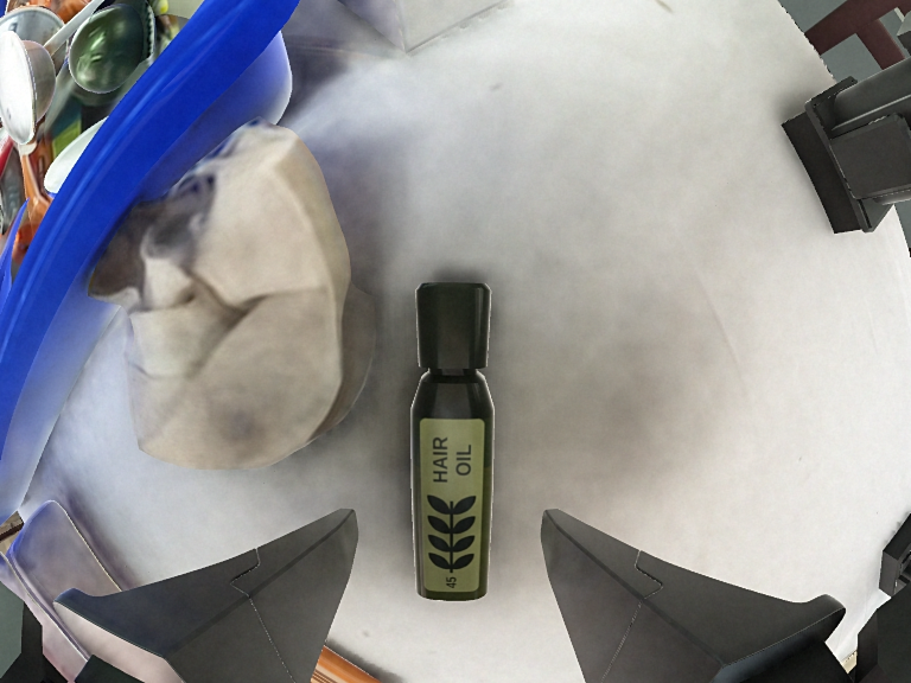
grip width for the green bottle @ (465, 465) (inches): 1.0
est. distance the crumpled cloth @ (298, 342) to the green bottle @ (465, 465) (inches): 2.4
